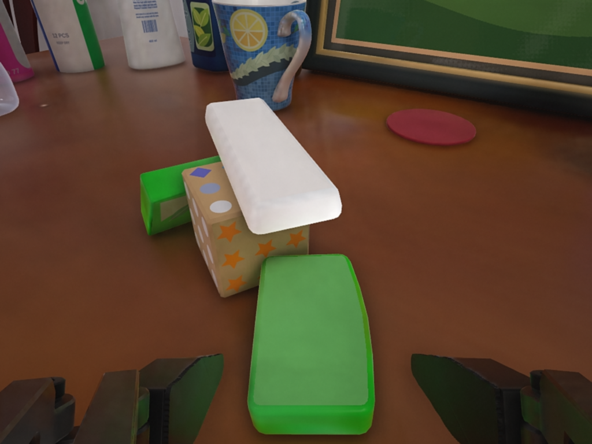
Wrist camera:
Question: Which is closer to where the photo was taken from, the white rectangular block @ (270,204) or the red round coaster @ (440,122)?
Answer: the white rectangular block

Question: Would a ruler show the green tissue pack @ (309,389) as wider than 10cm? (yes/no)
Answer: no

Question: Compare the depth of the green tissue pack @ (309,389) and the white shampoo bottle @ (141,22). Which is farther?
Answer: the white shampoo bottle

